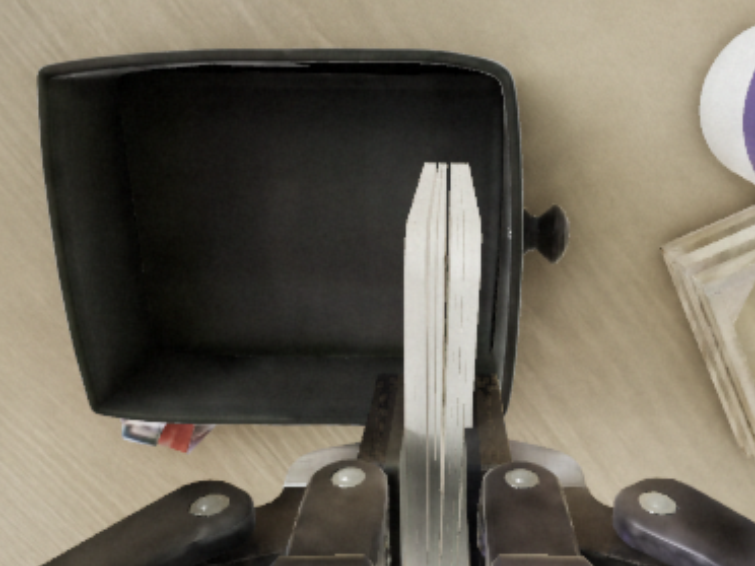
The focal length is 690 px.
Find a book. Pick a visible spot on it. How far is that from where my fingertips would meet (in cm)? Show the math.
Where the fingertips would meet: at (439, 420), depth ≈ 14.8 cm
Book: at (427, 556), depth ≈ 13.0 cm
Ahead = object depth − fingertip depth = 13.0 − 14.8 = -1.8 cm
Right of the fingertips ≈ -0.2 cm
Down from the fingertips ≈ 2.2 cm
Distance = √(ahead² + right² + down²) = √((-1.8)² + (-0.2)² + 2.2²) = 2.8 cm
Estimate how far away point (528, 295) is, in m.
0.320
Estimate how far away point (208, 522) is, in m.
0.092
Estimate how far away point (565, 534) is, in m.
0.090
